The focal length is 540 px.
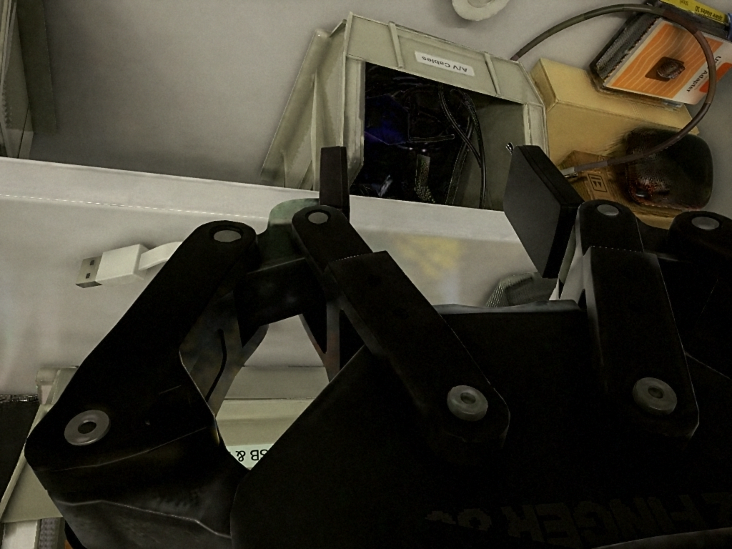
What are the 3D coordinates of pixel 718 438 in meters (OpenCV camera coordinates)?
(0.047, 0.022, 0.072)

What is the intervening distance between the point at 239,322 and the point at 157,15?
18.17 inches

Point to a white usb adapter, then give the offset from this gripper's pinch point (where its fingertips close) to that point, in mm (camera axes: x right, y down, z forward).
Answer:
(111,274), offset (-118, 30, 52)

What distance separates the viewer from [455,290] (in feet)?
1.00

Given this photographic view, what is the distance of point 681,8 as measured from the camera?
0.52 metres

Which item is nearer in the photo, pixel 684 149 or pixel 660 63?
pixel 660 63

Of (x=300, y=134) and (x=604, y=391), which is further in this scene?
(x=300, y=134)

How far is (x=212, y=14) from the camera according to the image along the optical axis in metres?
0.48

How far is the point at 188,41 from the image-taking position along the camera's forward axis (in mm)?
500

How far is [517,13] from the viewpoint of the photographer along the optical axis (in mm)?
522

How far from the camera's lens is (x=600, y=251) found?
96mm

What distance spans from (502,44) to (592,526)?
56.9cm

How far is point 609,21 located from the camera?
545 mm

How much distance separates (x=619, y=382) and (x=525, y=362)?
0.57 inches

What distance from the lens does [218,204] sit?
0.699 ft

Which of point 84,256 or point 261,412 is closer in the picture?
point 84,256

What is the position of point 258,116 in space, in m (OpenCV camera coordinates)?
(-0.119, -0.174, 0.594)

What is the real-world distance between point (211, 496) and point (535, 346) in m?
0.05
